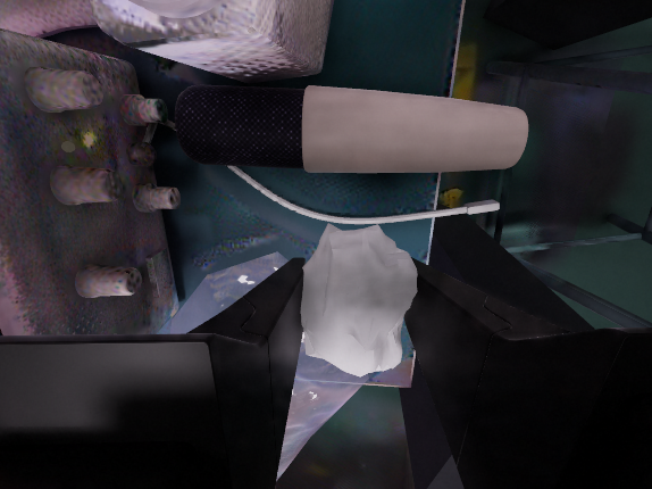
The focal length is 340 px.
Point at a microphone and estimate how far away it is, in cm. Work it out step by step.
Pixel: (256, 122)
Endpoints: (174, 127), (527, 131)
Size in the image = √((527 − 174)² + (131 − 127)²) = 353 px
Actual size ≈ 13.7 cm
Distance = focal length × actual size / size in the image = 340 × 13.7 / 353 = 13.2 cm
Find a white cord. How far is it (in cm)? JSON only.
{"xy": [495, 205], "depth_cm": 16.5}
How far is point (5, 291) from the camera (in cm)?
9.4
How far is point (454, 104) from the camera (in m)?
0.132
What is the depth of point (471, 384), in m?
0.068
